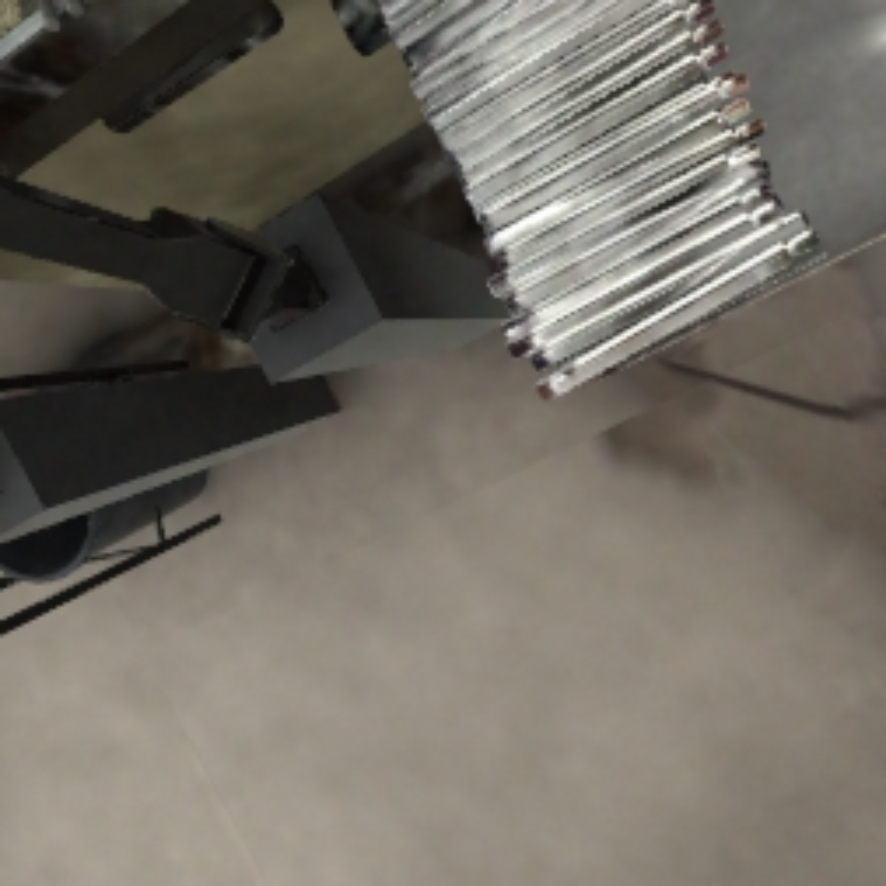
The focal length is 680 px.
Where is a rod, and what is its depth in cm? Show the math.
Position in the image: (660, 89)
Edges: (465, 199), (724, 48)
Size in pixels = √((724 − 465)² + (199 − 48)²) = 300 px
Actual size ≈ 17.0 cm
Depth = focal length × actual size / size in pixels = 680 × 17.0 / 300 = 38.5 cm
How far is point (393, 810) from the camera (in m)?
1.706
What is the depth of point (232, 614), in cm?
172.1
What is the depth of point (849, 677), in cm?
146.5
